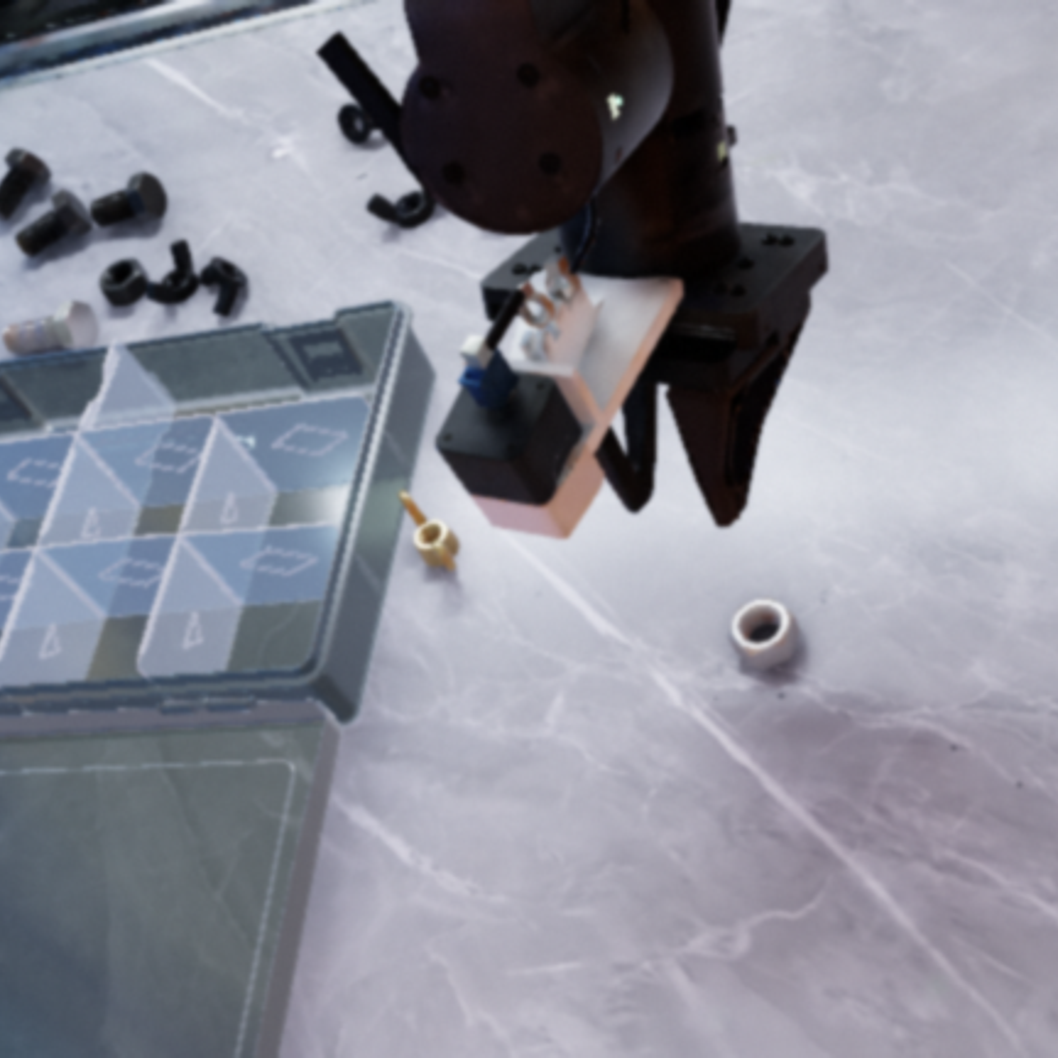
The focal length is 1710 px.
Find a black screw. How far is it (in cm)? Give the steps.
Pixel: (128, 204)
Edge pixels: (90, 204), (166, 193)
Span in the image = √((166 - 90)² + (204 - 193)²) = 77 px
Physical span ≈ 4.3 cm
Distance from the camera = focal length · physical span / span in the image = 1710 · 4.3 / 77 = 95.5 cm
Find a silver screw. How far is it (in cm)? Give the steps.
Pixel: (50, 329)
Edge pixels: (5, 330), (97, 323)
Span in the image = √((97 - 5)² + (330 - 323)²) = 92 px
Physical span ≈ 5.2 cm
Distance from the camera = focal length · physical span / span in the image = 1710 · 5.2 / 92 = 96.7 cm
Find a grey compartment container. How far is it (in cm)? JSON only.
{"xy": [77, 772], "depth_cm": 70.6}
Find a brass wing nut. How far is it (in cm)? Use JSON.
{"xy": [442, 540], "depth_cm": 72.7}
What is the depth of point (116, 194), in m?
0.953
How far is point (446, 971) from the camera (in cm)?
62.1
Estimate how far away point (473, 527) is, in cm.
74.0
